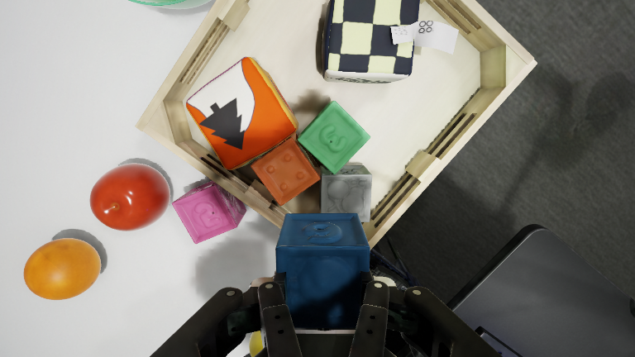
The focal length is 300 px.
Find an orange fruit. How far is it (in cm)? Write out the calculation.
Position in the image: (56, 274)
Edges: (48, 242), (75, 296)
Size in pixels = sqrt((75 - 48)**2 + (296 - 242)**2) = 60 px
True size ~ 7.0 cm
Distance from the camera = focal length * true size / size in pixels = 300 * 7.0 / 60 = 35.0 cm
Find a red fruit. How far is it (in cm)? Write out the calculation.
Position in the image: (132, 188)
Edges: (105, 172), (154, 222)
Size in pixels = sqrt((154 - 105)**2 + (222 - 172)**2) = 70 px
True size ~ 7.3 cm
Distance from the camera = focal length * true size / size in pixels = 300 * 7.3 / 70 = 31.3 cm
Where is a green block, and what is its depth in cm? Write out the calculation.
Position in the image: (333, 150)
Edges: (314, 118), (353, 156)
Size in pixels = sqrt((353 - 314)**2 + (156 - 118)**2) = 54 px
True size ~ 5.6 cm
Distance from the camera = focal length * true size / size in pixels = 300 * 5.6 / 54 = 31.1 cm
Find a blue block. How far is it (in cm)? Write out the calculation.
Position in the image: (308, 261)
Edges: (322, 213), (322, 328)
Size in pixels = 328 - 213 = 115 px
True size ~ 7.5 cm
Distance from the camera = focal length * true size / size in pixels = 300 * 7.5 / 115 = 19.6 cm
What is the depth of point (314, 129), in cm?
31.3
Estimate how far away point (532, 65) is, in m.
0.304
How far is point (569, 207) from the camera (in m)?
1.181
